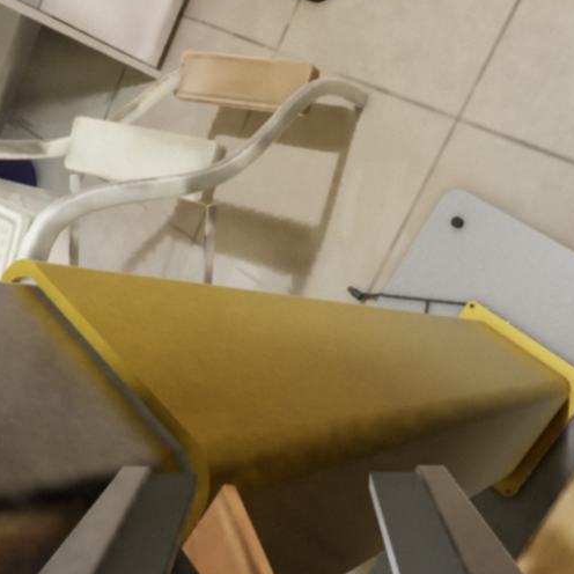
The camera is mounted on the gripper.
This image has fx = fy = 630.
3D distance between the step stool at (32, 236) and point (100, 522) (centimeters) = 55.9
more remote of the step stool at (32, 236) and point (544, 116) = point (544, 116)
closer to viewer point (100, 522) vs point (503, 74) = point (100, 522)
